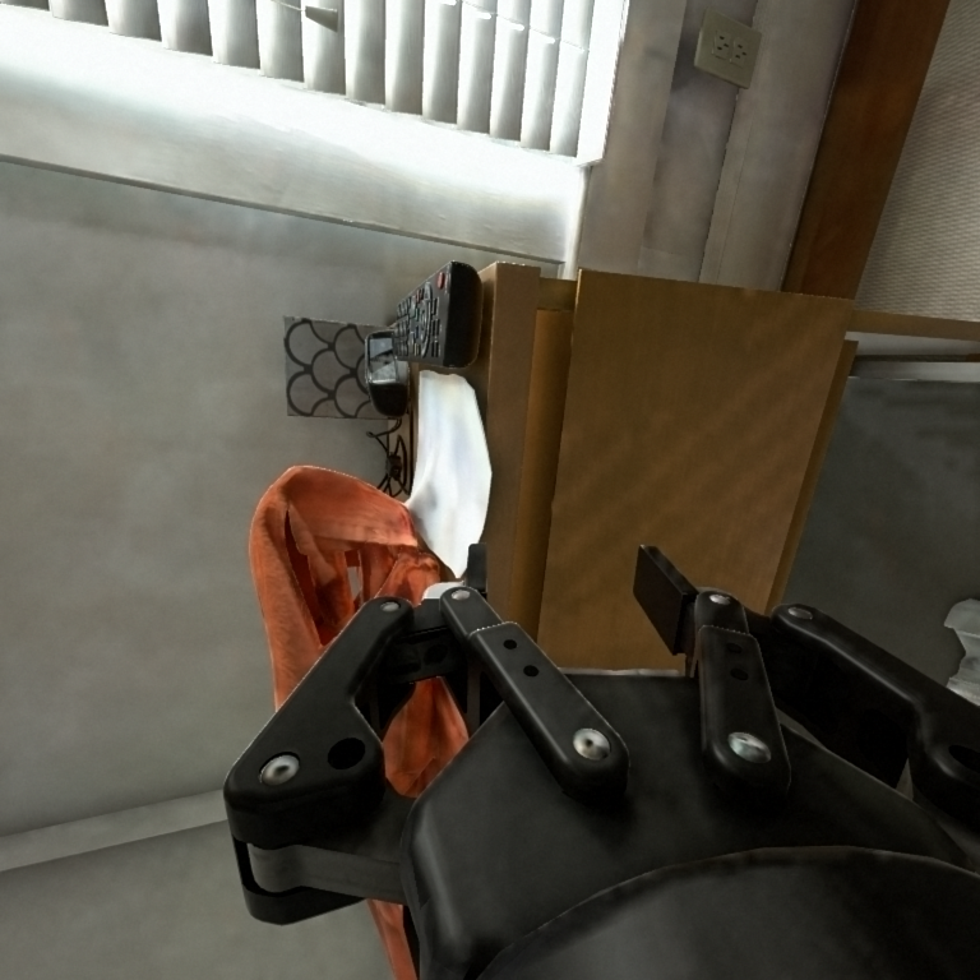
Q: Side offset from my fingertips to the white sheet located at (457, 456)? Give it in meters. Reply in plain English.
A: The left/right displacement of the white sheet located at (457, 456) relative to the tool tip is 0.047 metres to the left.
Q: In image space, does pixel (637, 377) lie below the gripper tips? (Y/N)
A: N.
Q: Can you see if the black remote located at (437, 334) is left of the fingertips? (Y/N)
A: Y
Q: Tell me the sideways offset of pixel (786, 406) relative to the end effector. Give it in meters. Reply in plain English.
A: The arm's lateral step to align the jaws with pixel (786, 406) is 0.175 metres to the right.
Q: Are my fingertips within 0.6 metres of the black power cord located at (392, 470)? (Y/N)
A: Y
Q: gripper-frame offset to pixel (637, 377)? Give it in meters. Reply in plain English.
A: To bring the fingertips to pixel (637, 377), the gripper must move 0.057 metres to the right, 0.069 metres up and 0.094 metres forward.
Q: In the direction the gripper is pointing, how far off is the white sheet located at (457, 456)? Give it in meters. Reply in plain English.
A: The white sheet located at (457, 456) lies ahead of the gripper tips, along the gripper axis, by 0.107 metres.
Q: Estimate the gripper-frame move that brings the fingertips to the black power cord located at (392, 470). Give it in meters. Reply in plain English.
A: The fingertips will meet the black power cord located at (392, 470) after a gripper-frame move of 0.143 metres to the left, 0.046 metres down and 0.342 metres forward.
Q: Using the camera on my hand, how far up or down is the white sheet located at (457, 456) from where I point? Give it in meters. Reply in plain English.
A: In end-effector coordinates, the vertical delta from the gripper's pointing axis to the white sheet located at (457, 456) is 0.021 metres up.
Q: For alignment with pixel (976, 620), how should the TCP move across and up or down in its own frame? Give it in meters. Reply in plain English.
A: In the wrist camera view, aligning the jaws with pixel (976, 620) takes a move of 0.373 metres to the right and 0.125 metres down.
